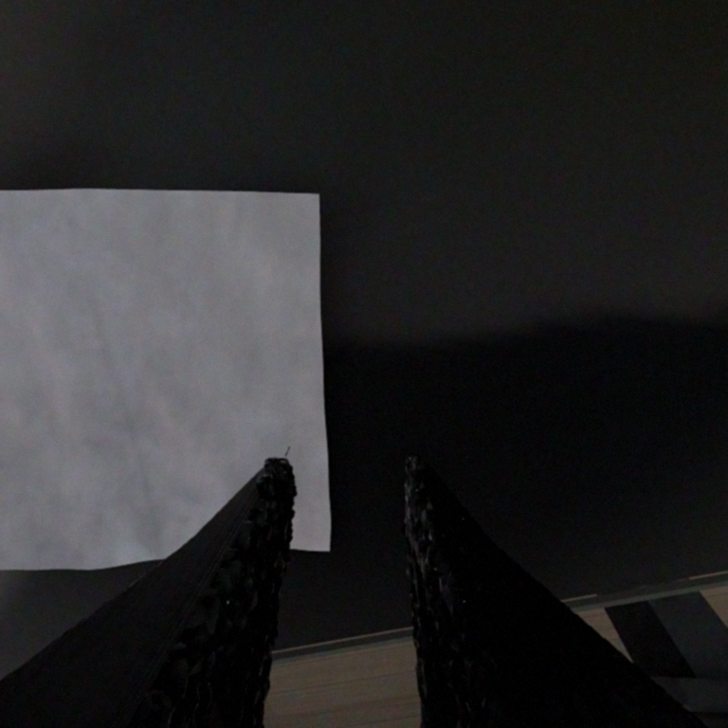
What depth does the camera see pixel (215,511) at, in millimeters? 140 mm
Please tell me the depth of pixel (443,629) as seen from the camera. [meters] 0.061 m
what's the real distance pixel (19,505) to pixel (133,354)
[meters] 0.066 m
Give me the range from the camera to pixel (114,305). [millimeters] 108 mm
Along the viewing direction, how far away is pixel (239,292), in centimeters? 10.7 cm
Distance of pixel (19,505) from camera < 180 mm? Yes
